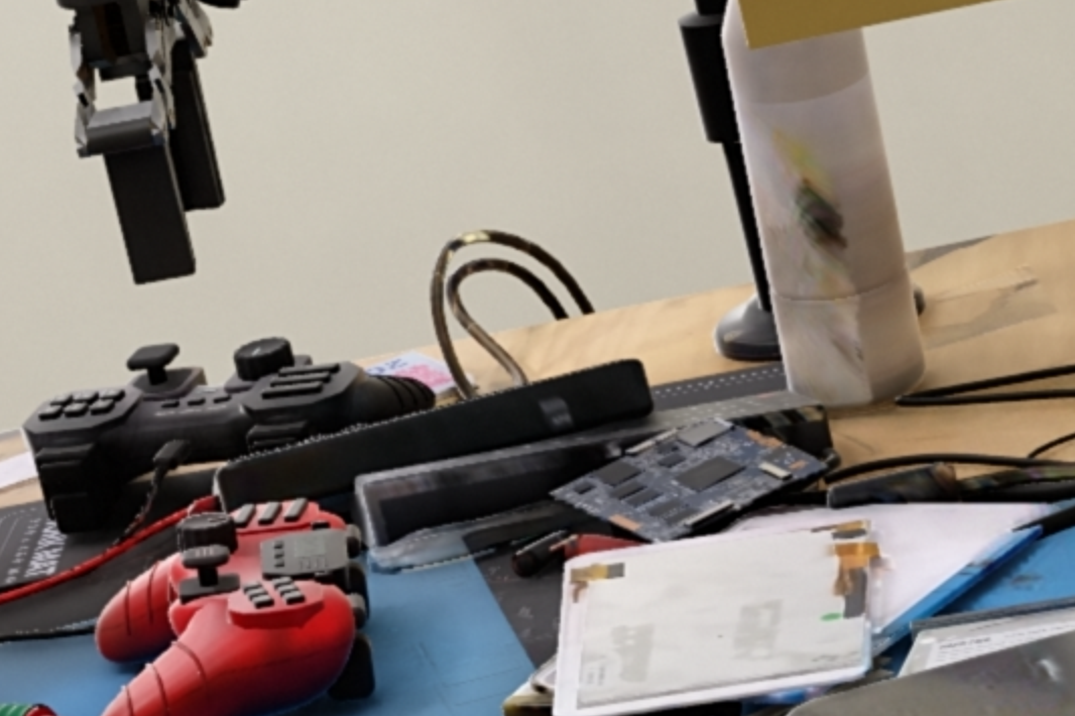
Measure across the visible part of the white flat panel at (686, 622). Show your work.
Actual size ≈ 11.1 cm
Endpoints: (558, 641), (870, 595)
Size in pixels = √((870 − 558)² + (641 − 595)²) = 315 px
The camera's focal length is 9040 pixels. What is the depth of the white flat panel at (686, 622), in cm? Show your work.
Depth = focal length × actual size / size in pixels = 9040 × 11.1 / 315 = 318.6 cm
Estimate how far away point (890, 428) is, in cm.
341.2
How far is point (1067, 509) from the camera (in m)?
3.22
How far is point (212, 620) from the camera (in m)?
3.20
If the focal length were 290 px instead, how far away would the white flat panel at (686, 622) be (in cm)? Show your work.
Depth = focal length × actual size / size in pixels = 290 × 11.1 / 315 = 10.2 cm
